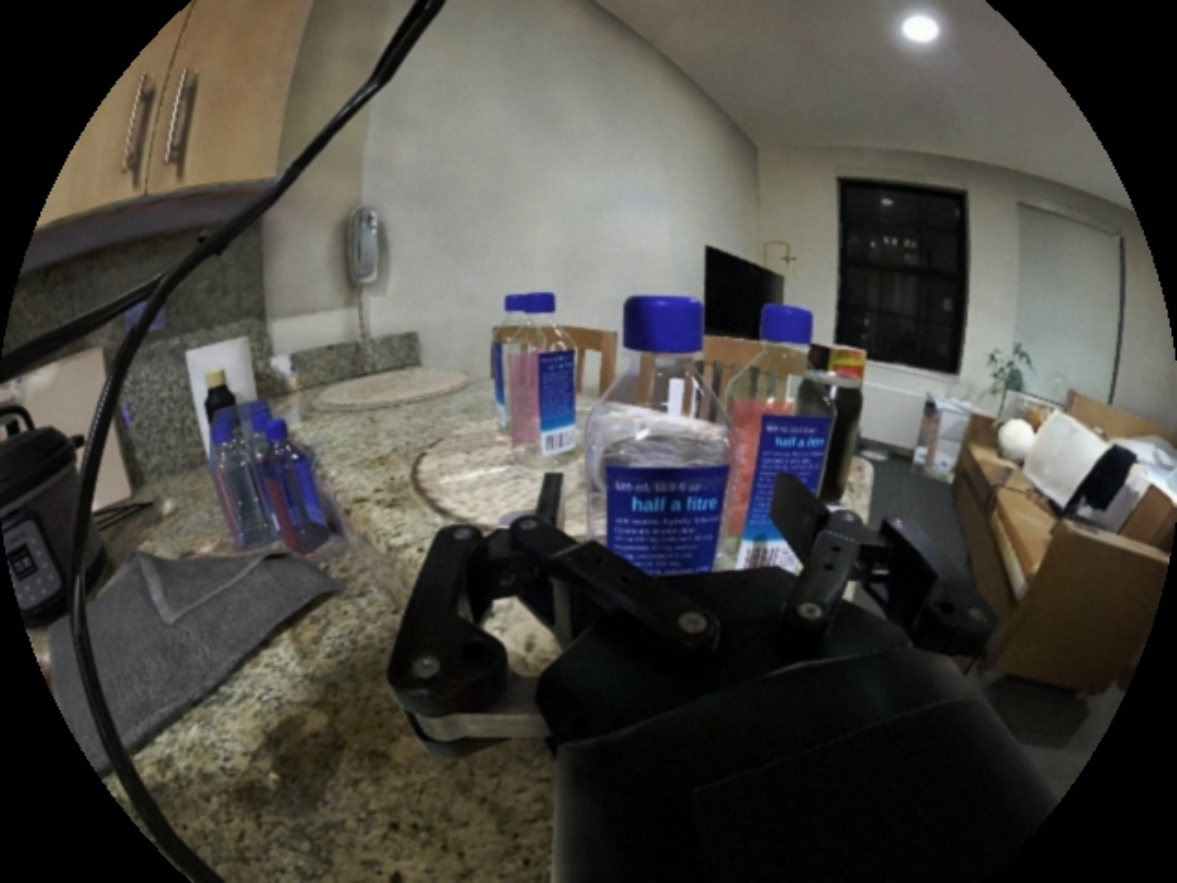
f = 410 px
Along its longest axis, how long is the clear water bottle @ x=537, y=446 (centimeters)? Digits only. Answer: 15.6
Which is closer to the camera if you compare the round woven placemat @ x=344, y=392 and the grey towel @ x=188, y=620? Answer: grey towel
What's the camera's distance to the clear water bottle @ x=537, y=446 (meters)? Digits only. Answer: 0.406
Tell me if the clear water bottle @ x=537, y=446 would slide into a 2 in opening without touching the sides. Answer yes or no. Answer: no
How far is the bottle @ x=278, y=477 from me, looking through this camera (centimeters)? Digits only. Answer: 39.5
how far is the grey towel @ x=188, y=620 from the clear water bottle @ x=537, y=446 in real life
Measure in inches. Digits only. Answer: 18.4
